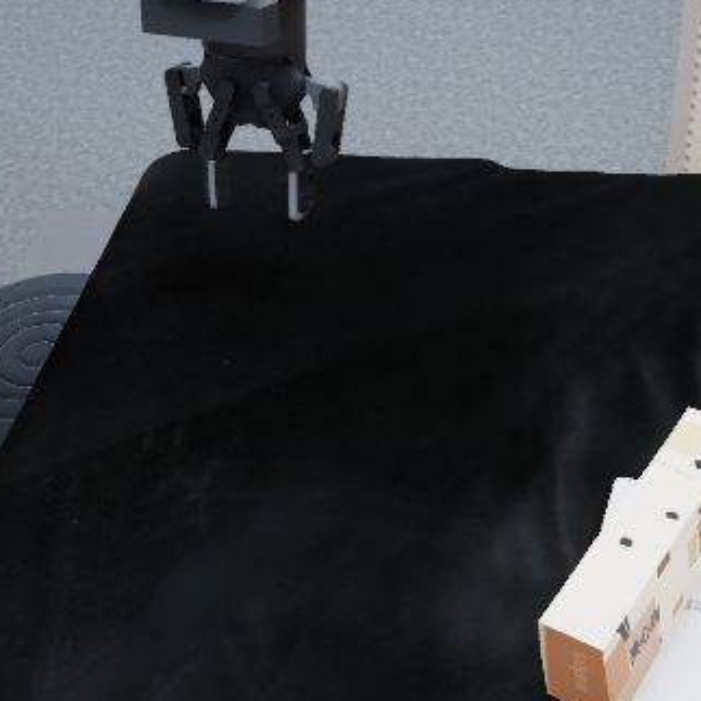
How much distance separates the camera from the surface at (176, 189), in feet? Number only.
4.9
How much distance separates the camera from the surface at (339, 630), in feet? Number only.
3.6
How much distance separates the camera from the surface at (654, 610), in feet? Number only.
3.3
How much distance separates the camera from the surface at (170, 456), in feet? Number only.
4.1
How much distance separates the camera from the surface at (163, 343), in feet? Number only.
4.4
